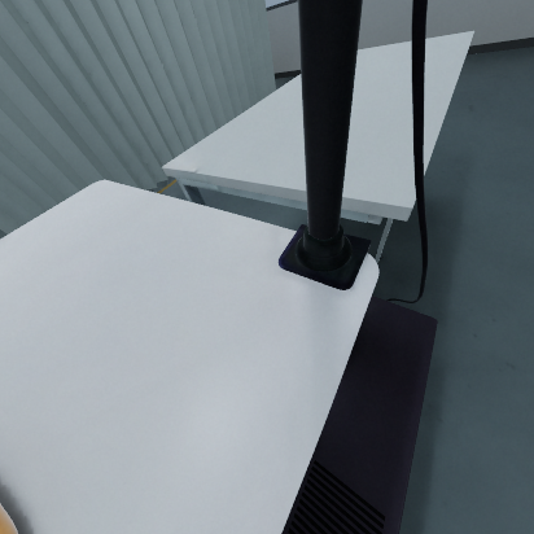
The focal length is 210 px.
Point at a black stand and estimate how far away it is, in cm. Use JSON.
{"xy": [320, 266], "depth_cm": 19.2}
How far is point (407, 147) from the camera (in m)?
0.396
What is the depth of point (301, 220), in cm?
145.4
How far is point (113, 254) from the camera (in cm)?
28.6
